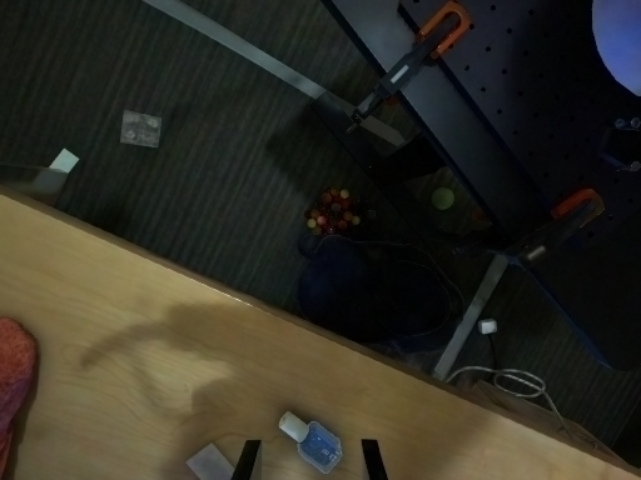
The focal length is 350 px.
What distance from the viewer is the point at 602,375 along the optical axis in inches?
47.92

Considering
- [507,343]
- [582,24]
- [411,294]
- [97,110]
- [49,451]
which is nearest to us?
[582,24]

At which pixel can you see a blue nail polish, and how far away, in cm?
[316, 443], 34.8 cm

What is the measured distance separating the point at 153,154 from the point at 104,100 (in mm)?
203

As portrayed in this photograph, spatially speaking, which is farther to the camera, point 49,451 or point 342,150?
point 342,150

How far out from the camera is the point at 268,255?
1.10 meters

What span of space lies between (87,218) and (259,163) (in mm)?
551

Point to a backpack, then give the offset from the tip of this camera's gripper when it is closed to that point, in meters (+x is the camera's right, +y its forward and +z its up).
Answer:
(413,291), offset (0.260, 0.784, -0.039)

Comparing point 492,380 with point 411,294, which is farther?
point 492,380

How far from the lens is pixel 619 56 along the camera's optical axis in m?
0.28

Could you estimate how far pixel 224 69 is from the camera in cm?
103.1

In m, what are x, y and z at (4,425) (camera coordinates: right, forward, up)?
(-0.291, 0.318, -0.171)

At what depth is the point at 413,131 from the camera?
1.08 m

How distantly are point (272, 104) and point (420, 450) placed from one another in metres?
0.96

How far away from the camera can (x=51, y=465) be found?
362 mm

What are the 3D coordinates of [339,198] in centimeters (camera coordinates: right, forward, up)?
(6.0, 106.7, 12.9)

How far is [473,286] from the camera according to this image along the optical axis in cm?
115.3

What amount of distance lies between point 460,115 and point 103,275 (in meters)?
0.38

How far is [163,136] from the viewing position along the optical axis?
1042 mm
